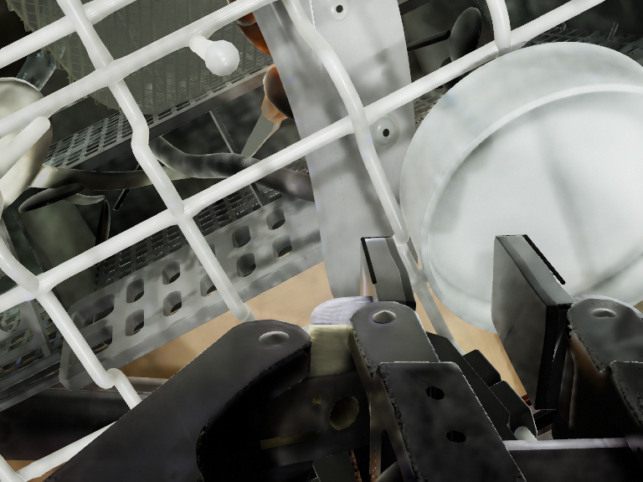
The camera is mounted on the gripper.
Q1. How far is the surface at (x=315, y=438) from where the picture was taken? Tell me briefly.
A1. Maybe 125mm.

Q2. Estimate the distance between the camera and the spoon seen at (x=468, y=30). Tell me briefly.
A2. Looks like 380mm.

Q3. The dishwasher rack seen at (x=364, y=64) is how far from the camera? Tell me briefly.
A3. Roughly 219mm from the viewpoint.

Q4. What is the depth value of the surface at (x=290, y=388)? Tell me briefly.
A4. It's about 120mm away.

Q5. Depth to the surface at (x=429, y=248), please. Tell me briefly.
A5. That's 194mm.

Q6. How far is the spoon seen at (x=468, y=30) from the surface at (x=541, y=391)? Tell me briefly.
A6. Looks like 277mm.

